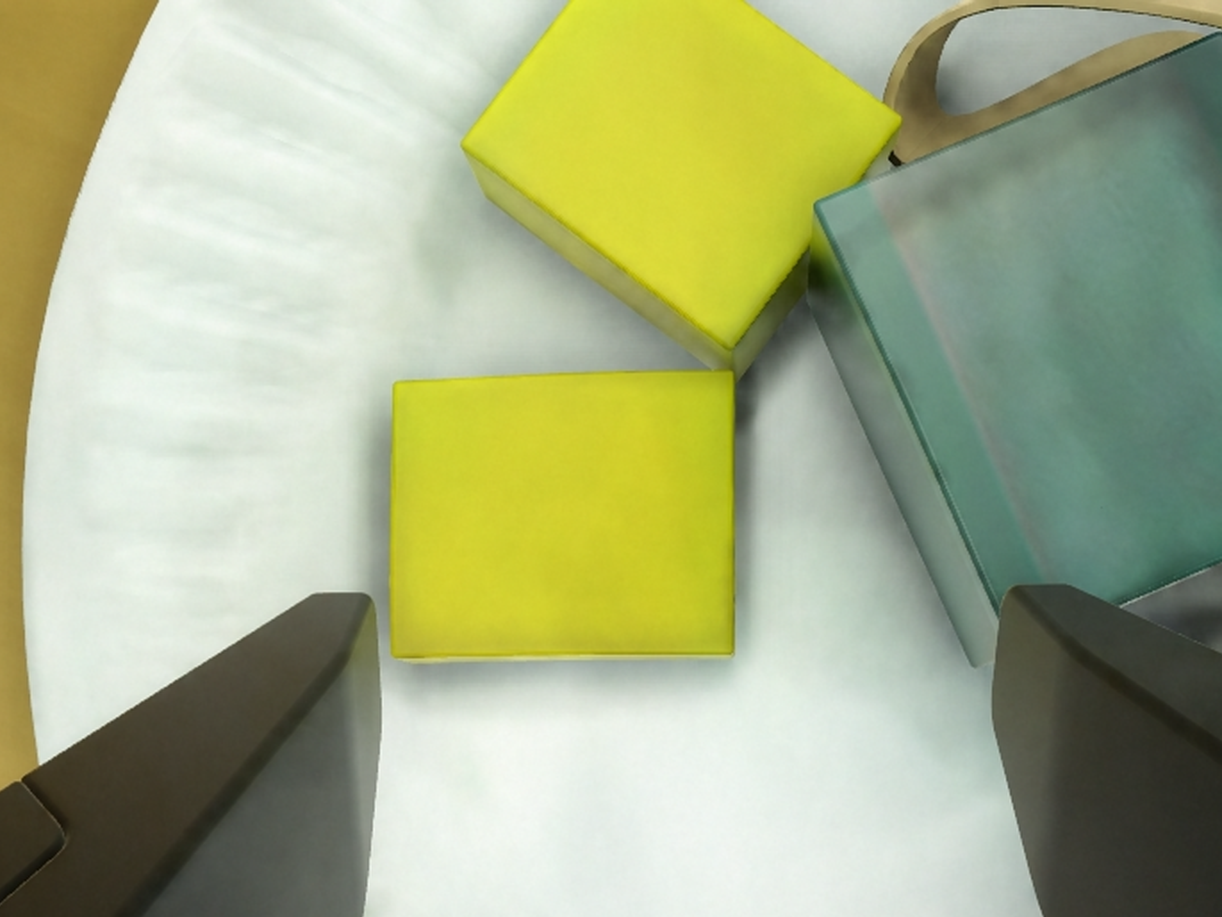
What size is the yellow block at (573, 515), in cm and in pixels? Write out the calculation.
True span ≈ 3.3 cm
Opposite edges: (391, 518), (734, 514)
Span in pixels = √((734 − 391)² + (518 − 514)²) = 343 px
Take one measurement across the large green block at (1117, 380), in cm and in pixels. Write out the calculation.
True span ≈ 4.0 cm
Opposite edges: (1006, 121), (1200, 573)
Span in pixels = √((1200 − 1006)² + (573 − 121)²) = 492 px
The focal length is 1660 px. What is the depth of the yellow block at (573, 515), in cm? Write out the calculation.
Distance from the camera = focal length × true span / span in pixels = 1660 × 3.3 / 343 = 16.0 cm
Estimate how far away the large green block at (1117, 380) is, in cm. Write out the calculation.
Distance from the camera = focal length × true span / span in pixels = 1660 × 4.0 / 492 = 13.5 cm
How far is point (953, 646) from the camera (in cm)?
16.1
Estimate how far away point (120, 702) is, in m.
0.159
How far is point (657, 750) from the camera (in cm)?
16.5
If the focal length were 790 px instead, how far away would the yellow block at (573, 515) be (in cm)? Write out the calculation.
Distance from the camera = focal length × true span / span in pixels = 790 × 3.3 / 343 = 7.6 cm
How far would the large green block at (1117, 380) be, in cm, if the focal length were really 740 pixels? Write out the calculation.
Distance from the camera = focal length × true span / span in pixels = 740 × 4.0 / 492 = 6.0 cm
